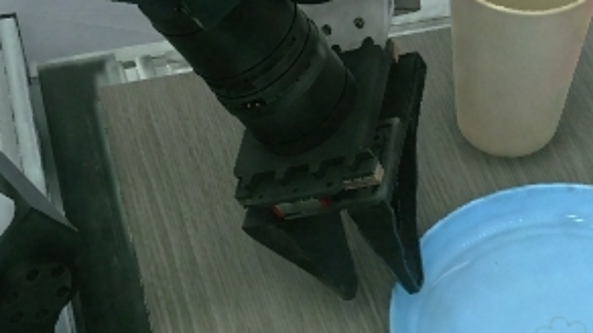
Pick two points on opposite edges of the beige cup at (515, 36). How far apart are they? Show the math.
Actual span ≈ 7.6 cm
Edges: (450, 36), (584, 36)
Span in pixels = 584 − 450 = 134 px
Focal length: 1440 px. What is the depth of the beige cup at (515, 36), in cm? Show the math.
Distance = focal length × actual span / span in pixels = 1440 × 7.6 / 134 = 81.7 cm
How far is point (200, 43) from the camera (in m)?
0.647
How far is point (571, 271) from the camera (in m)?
0.818
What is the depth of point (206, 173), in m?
0.859
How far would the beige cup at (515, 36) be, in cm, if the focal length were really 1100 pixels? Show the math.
Distance = focal length × actual span / span in pixels = 1100 × 7.6 / 134 = 62.4 cm
